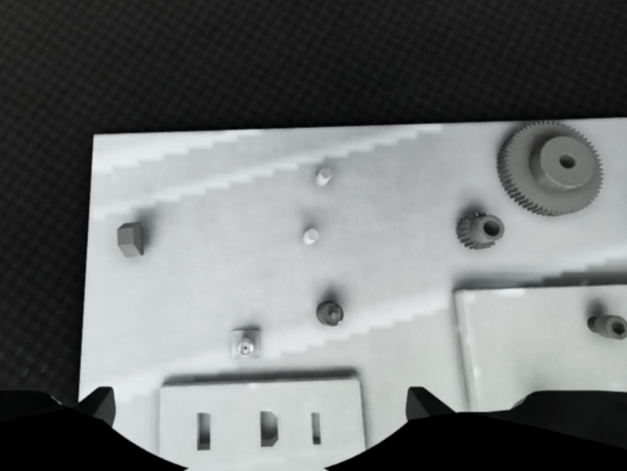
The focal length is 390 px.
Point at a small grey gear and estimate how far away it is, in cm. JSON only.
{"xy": [477, 224], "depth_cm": 23.7}
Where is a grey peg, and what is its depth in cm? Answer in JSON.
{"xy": [128, 240], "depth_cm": 22.9}
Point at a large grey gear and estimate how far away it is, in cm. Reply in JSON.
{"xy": [548, 167], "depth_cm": 24.3}
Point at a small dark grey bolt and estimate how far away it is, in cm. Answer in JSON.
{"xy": [609, 327], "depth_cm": 21.6}
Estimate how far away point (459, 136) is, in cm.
27.0
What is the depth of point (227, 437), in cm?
22.3
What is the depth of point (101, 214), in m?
0.258
